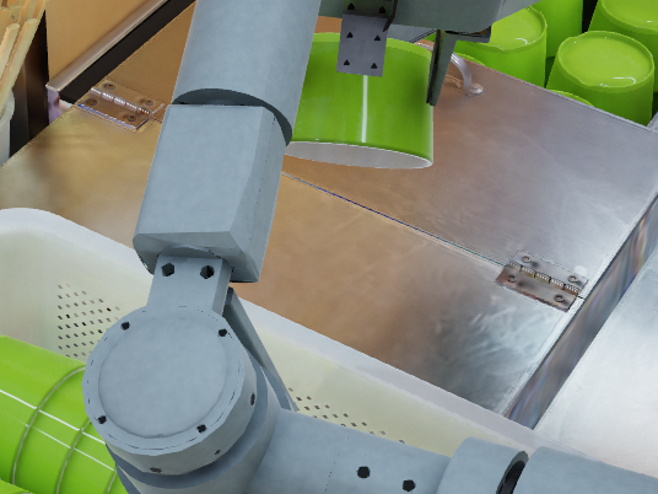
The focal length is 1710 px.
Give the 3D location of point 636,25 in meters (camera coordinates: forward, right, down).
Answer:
(1.711, 0.305, -0.220)

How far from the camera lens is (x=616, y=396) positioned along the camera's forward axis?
1316 millimetres

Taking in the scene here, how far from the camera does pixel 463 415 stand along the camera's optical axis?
1.07 meters

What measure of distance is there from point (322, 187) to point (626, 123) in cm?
27.1

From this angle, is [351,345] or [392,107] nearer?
[392,107]

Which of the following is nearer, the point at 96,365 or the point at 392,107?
the point at 96,365

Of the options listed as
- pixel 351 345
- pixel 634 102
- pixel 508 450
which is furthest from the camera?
pixel 634 102

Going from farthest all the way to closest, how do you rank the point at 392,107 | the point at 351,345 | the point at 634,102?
the point at 634,102, the point at 351,345, the point at 392,107

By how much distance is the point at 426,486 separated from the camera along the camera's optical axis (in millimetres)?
661

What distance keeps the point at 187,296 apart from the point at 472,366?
1.801ft

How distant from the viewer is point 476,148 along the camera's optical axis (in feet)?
4.53

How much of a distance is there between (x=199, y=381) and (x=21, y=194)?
0.68 metres

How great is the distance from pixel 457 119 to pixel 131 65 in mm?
275

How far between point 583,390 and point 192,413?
719 mm

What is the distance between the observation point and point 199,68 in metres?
0.71

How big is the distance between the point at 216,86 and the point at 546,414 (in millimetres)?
661

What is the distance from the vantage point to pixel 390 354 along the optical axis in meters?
1.20

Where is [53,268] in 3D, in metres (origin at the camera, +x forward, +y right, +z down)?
(1.187, -0.192, 0.015)

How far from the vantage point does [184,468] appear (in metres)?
0.66

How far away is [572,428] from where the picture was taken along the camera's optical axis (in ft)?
4.22

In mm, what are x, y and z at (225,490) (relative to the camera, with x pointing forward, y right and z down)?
(677, -41, 97)

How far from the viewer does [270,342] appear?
1118 millimetres

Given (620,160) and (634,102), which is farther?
(634,102)
